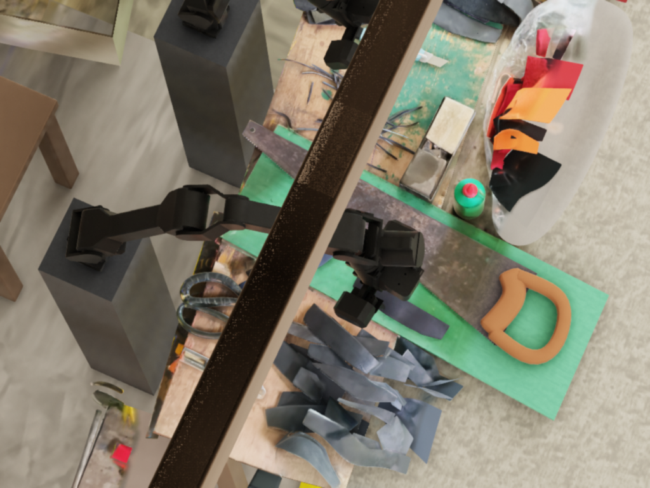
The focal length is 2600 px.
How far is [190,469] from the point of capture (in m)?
2.612

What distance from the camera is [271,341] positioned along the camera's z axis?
104.49 inches

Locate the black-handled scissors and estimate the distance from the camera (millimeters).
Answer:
(222, 279), 4403 millimeters

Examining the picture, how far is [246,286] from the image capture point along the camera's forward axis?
8.725 ft

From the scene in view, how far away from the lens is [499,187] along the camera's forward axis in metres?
4.430

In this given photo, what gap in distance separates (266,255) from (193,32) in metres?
1.917

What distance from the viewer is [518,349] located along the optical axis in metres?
4.340

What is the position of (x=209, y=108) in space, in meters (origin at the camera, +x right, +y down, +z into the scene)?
(-0.214, -0.250, 4.818)

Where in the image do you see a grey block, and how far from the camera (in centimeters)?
(429,177), 441.6 centimeters

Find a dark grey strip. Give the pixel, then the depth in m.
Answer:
(327, 323), 4.354 m

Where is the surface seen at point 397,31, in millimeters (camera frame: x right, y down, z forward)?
(79, -231, 2822)

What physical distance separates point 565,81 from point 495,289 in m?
0.381

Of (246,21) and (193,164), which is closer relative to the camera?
(246,21)

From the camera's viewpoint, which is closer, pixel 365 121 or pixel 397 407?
pixel 365 121

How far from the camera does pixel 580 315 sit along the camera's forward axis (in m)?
4.376

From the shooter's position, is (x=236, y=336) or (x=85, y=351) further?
(x=85, y=351)

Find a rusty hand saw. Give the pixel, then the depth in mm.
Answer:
(449, 264), 4401 mm

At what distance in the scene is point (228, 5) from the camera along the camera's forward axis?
4.537m

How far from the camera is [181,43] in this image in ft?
14.876

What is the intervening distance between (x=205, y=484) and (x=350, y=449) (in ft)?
5.562

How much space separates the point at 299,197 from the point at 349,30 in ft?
4.976

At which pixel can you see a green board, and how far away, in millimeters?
(463, 338), 4371 millimeters
